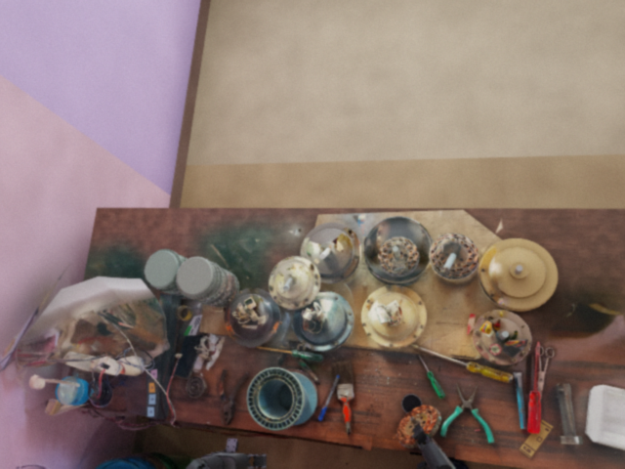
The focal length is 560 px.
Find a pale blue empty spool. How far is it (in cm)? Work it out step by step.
Position in the image: (296, 394)
Edge pixels: (282, 368), (282, 429)
Size in pixels = 429 - 368 = 61 px
True size: about 15.8 cm
Depth = focal length * true size / size in pixels = 560 * 15.8 / 61 = 145.0 cm
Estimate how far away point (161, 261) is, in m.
1.701
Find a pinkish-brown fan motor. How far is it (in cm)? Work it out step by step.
Position in the image: (497, 347)
Edge pixels: (501, 309), (501, 365)
Size in pixels = 365 - 309 = 56 px
True size: about 14.4 cm
Depth = focal length * true size / size in pixels = 560 * 14.4 / 56 = 144.0 cm
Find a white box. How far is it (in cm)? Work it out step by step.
Position in the image: (605, 428)
Edge pixels: (611, 446), (617, 387)
Size in pixels = sqrt((617 - 611)^2 + (446 - 387)^2) = 59 px
True size: about 14.2 cm
Depth = focal length * true size / size in pixels = 560 * 14.2 / 59 = 134.8 cm
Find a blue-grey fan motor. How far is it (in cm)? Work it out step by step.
Position in the image: (325, 330)
Edge pixels: (299, 341), (349, 304)
Size in pixels = sqrt((349 - 299)^2 + (341 - 304)^2) = 62 px
True size: about 18.3 cm
Depth = focal length * true size / size in pixels = 560 * 18.3 / 62 = 165.3 cm
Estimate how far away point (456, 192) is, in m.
2.441
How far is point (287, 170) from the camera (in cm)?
272.5
